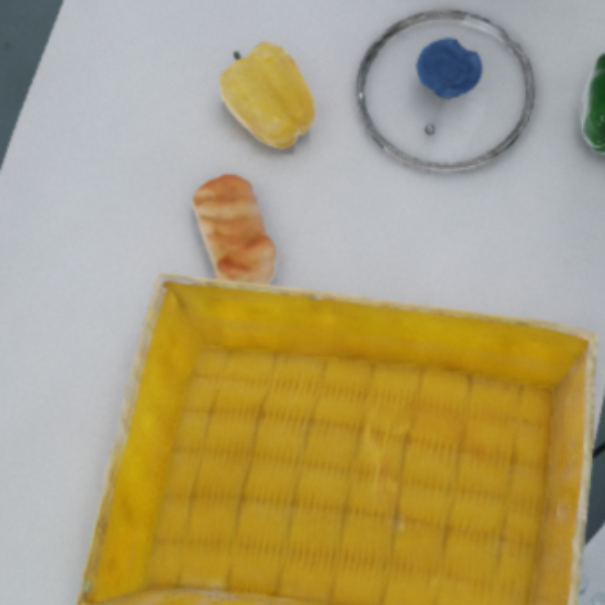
Q1. is the yellow basket at (297, 460) further away than 300 cm from cam
A1. no

Q2. Let me know the depth of the point at (26, 206). Answer in centimeters. No need to be exact.
A2. 133 cm

Q3. Between the clear glass pot lid at (472, 103) and the yellow basket at (297, 460), what's the distance, in centimeters? No need to be exact.
A3. 37 cm

Q4. Distance of the clear glass pot lid at (472, 103) from camera < 210 cm?
A4. yes

Q5. What's the distance to the orange brown bread roll at (234, 227) from the camera position, in centimeters? No need to be exact.
A5. 127 cm

Q6. Compute the norm of the vector from the point at (177, 524) to the orange brown bread roll at (234, 227). Answer in centimeters. No need to be exact.
A6. 27 cm

Q7. Please estimate how far the yellow bell pepper at (252, 83) lies from the point at (164, 370). Answer in centimeters. No need to be exact.
A7. 28 cm

Q8. Quick one: depth of the yellow bell pepper at (252, 83), in centimeters? No need to be exact.
A8. 129 cm

